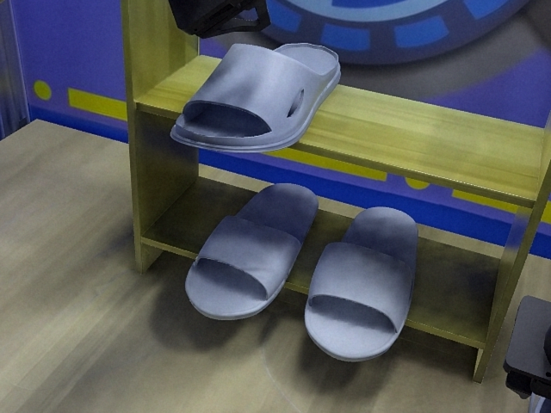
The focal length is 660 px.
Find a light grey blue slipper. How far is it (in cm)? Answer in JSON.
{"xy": [215, 289], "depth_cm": 70.4}
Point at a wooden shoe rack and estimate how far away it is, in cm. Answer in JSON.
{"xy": [512, 152], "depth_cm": 64.3}
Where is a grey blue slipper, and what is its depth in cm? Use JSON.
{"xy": [261, 102], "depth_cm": 60.9}
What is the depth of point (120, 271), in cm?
81.8
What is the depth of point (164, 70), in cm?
72.6
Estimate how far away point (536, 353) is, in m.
0.49
